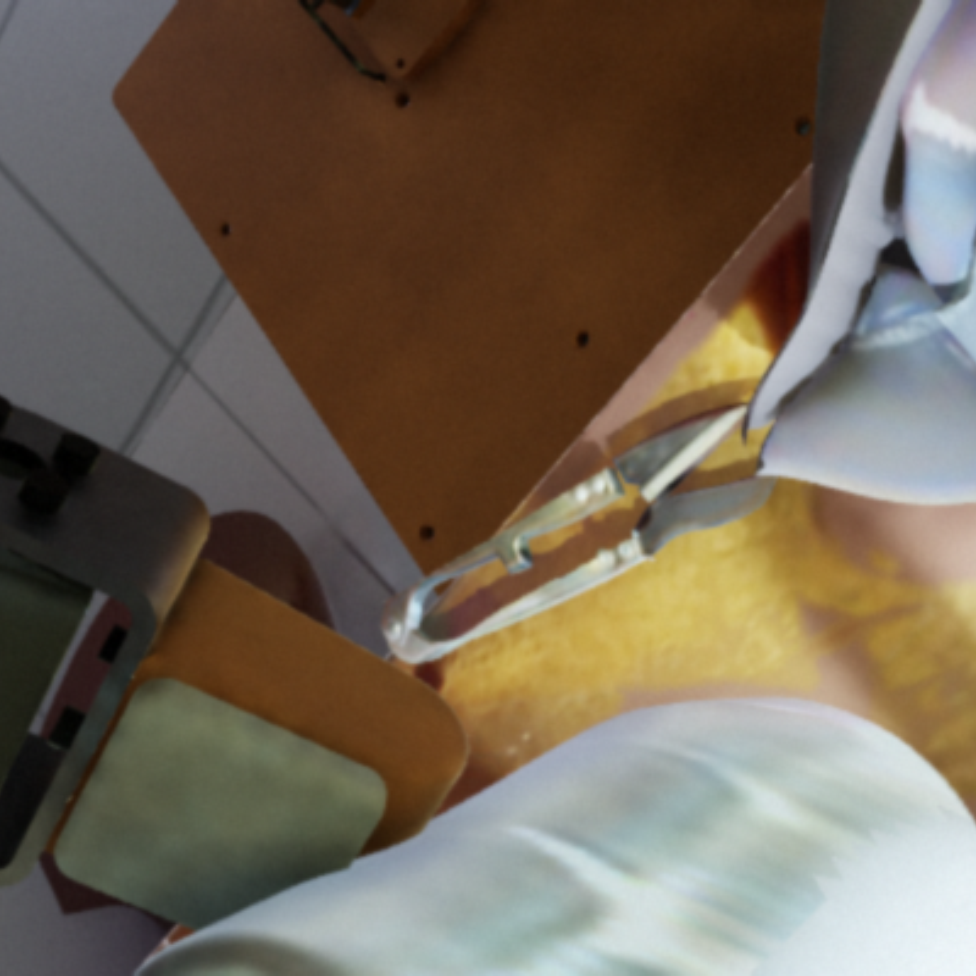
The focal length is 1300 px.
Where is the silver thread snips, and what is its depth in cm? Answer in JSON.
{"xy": [696, 435], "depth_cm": 28.0}
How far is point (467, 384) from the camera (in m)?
0.881
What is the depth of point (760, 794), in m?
0.139
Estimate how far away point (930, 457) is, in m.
0.234
